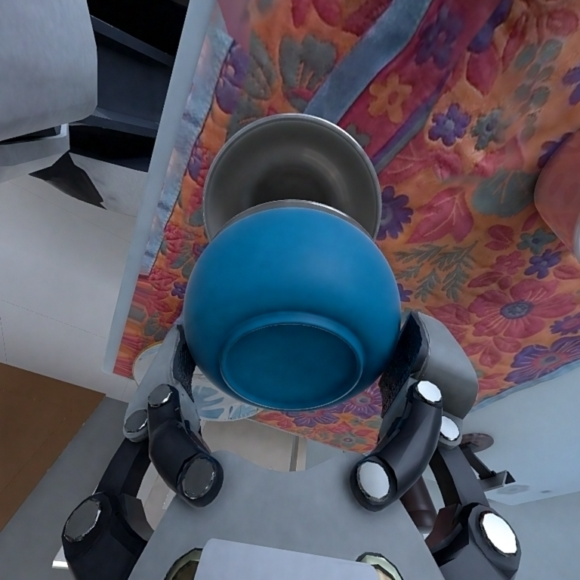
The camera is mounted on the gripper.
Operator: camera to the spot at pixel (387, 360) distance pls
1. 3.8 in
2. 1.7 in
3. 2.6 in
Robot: 1
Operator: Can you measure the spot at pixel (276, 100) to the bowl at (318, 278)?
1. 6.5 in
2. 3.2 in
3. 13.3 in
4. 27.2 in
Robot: 1
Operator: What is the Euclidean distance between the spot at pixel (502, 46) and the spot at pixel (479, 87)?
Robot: 0.8 in.
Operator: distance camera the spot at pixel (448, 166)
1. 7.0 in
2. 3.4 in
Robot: 1
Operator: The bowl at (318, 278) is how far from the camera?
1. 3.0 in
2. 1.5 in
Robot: 1
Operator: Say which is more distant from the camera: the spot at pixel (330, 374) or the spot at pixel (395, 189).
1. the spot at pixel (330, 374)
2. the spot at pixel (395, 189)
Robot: 2
